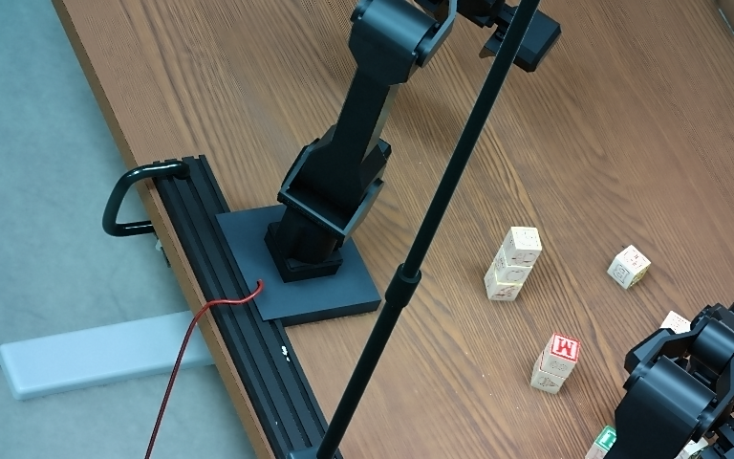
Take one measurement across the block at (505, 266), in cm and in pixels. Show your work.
Actual span ~ 4.1 cm
Edges: (494, 258), (524, 281)
Span in the image = sqrt((524 - 494)**2 + (281 - 258)**2) = 38 px
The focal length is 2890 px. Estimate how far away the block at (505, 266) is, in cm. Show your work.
Depth = focal length * actual span / span in the image = 2890 * 4.1 / 38 = 311.8 cm
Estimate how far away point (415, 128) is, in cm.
324.8
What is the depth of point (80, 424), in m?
3.77
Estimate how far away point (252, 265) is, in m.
3.03
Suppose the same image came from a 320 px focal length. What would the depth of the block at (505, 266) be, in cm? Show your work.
Depth = focal length * actual span / span in the image = 320 * 4.1 / 38 = 34.5 cm
